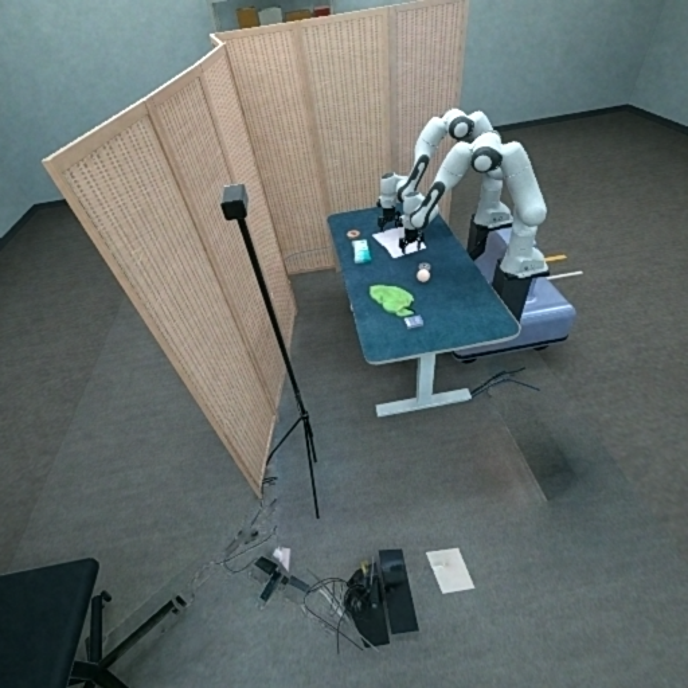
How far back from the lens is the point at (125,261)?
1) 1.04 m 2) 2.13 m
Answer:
1
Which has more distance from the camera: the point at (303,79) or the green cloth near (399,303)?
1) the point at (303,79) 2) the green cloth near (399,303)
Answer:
1
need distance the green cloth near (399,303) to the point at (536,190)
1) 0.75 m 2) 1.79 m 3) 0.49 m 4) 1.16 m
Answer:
1
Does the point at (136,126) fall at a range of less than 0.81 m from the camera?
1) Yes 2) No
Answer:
2
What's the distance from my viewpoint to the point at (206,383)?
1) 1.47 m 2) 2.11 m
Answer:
1
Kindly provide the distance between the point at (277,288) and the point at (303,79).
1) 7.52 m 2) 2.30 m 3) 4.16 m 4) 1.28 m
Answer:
4
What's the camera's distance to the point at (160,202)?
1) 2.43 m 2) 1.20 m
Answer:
2
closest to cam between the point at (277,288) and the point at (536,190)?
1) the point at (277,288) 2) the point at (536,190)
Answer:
2
